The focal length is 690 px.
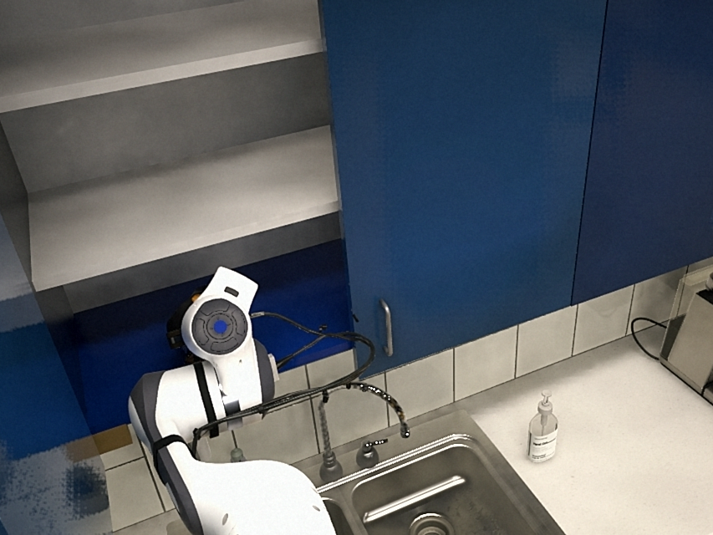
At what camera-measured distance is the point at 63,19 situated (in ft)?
3.54

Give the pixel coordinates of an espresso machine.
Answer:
(708, 349)

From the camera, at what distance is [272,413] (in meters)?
1.68

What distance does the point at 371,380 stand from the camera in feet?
5.78

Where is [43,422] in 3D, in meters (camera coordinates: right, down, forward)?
(-0.334, 0.166, 0.744)

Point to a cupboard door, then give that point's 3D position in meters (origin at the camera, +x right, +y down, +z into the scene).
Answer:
[646, 221], at (0.558, -0.088, 1.315)

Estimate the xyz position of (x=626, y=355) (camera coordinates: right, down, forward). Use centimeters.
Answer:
(80.6, 26.3, 204.1)

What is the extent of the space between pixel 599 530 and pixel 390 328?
2.686ft

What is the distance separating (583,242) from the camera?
127.3cm

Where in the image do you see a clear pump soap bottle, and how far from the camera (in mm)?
(536, 444), 1697 mm

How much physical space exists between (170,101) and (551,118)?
25.43 inches

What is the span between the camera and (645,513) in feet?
5.21

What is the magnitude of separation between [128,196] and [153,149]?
0.13m

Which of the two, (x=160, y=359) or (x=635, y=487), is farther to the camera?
(x=635, y=487)

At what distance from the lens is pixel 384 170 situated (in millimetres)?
1026

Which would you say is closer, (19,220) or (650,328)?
(19,220)

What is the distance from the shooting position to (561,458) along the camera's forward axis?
5.717 ft

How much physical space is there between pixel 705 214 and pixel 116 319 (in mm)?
1174

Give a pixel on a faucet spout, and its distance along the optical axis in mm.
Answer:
(399, 410), 1546 mm

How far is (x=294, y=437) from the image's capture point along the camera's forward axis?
69.00 inches

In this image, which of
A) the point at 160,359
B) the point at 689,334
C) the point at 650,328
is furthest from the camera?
the point at 650,328
